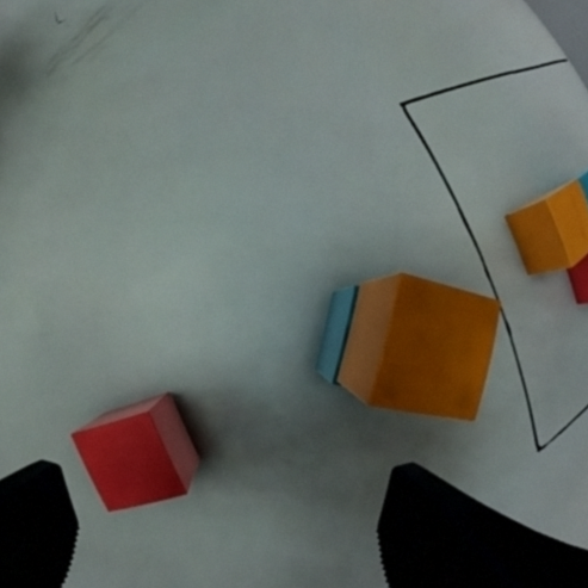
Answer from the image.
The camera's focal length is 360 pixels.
From the wrist cam's point of view, where is the orange block @ 422,351 relative to the gripper's aim, horizontally and vertically (mm)? Reply in plain English.
57 millimeters to the right and 24 millimeters up in the gripper's frame.
how do i move the hand so it points straight at the blue block @ 333,334, left/right and up/down
I need it in mm. Tell me briefly.
Approximately 44 millimeters to the right and 13 millimeters up.
Work out how far the gripper fingertips are from the red block @ 123,456. I need it in mm. Tell me briefly.
About 83 millimeters.
Relative to my fingertips, how far to the side is pixel 327,61 (mm)? Tell me briefly.
56 millimeters to the right, more or less.
